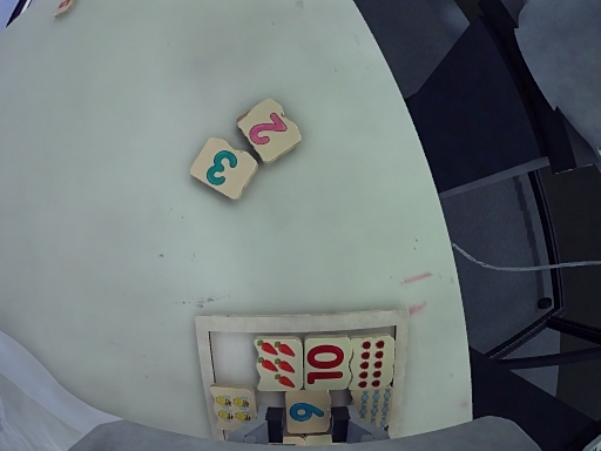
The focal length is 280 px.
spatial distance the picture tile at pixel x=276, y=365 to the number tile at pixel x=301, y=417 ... 1.6 inches
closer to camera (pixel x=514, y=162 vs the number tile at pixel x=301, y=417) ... The number tile at pixel x=301, y=417
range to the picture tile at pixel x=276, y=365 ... 5.9 inches
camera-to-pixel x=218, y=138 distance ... 6.5 inches
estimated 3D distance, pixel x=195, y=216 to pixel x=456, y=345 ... 7.6 inches
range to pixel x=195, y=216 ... 6.4 inches
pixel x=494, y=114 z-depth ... 7.9 inches
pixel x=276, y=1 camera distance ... 6.8 inches
